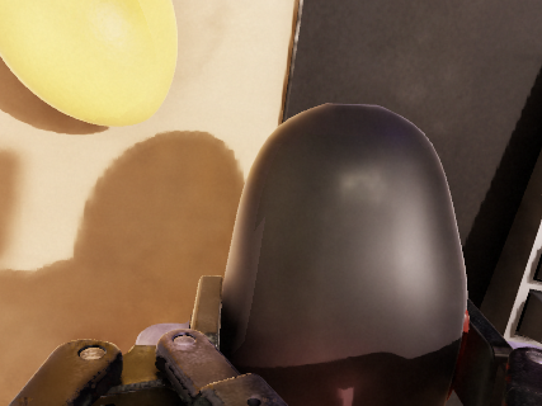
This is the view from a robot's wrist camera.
### What's the distance to the spot at (466, 154) from the camera position? Tell me briefly.
Roughly 8.8 inches.

### What's the distance to the spot at (19, 48) from the camera position? Tell me briefly.
Roughly 6.4 inches.

### What's the distance to the spot at (503, 358) from the camera position? Tell me briefly.
Roughly 5.0 inches.

### What's the distance to the spot at (350, 61) from the camera position? Tell me briefly.
Roughly 8.3 inches.

### What's the distance to the spot at (210, 363) from the camera position? Tell me briefly.
Roughly 4.2 inches.

### What's the distance to the spot at (225, 61) from the camera position? Tell me briefly.
Roughly 8.3 inches.

### Distance between the spot at (225, 61) and the spot at (19, 48) please
Answer in a sentence.
They're about 3.0 inches apart.

### Distance of the spot at (350, 61) relative to the spot at (503, 358)? Answer in a sentence.
That's roughly 5.0 inches.

